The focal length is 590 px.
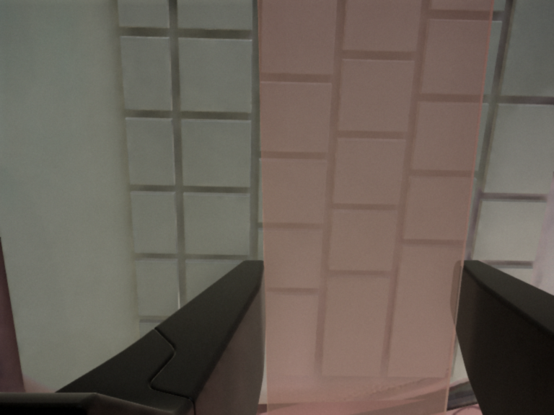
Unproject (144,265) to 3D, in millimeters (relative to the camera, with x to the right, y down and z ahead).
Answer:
(-33, 14, 145)

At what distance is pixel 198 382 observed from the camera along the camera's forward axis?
6.2cm

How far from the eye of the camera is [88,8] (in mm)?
124

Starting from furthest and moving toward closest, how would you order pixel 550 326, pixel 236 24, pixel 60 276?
pixel 60 276 > pixel 236 24 > pixel 550 326

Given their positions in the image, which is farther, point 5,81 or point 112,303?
point 112,303

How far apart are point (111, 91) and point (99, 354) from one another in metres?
0.071

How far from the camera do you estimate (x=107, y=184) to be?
0.139 m

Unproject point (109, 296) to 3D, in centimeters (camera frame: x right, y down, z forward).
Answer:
(-4.3, 2.3, 15.0)

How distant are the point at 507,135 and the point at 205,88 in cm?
6.9

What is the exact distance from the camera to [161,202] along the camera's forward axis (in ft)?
0.456

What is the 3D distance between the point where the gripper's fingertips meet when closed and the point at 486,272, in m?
0.025

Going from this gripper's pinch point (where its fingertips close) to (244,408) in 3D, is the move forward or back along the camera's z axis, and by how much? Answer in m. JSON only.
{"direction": "back", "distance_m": 0.026}

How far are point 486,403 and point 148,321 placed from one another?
8.9 centimetres

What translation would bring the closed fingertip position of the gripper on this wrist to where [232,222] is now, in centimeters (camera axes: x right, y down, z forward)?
(-2.4, -1.1, 3.0)

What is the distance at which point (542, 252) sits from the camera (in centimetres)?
14.7

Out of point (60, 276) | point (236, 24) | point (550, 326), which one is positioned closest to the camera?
point (550, 326)

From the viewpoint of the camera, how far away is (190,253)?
0.472ft

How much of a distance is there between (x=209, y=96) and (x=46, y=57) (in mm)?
36

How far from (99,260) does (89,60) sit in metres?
0.049

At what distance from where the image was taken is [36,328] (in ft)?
0.503

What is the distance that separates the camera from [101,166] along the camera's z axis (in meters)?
0.137

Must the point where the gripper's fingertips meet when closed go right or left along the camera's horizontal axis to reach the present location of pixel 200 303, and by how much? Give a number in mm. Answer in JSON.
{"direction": "left", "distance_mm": 24}

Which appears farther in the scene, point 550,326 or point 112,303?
point 112,303

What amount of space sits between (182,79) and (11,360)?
0.332 ft

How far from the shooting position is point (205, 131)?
0.435ft

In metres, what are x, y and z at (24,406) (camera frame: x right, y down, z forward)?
(-0.015, 0.012, 0.035)

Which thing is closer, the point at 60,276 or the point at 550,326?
the point at 550,326
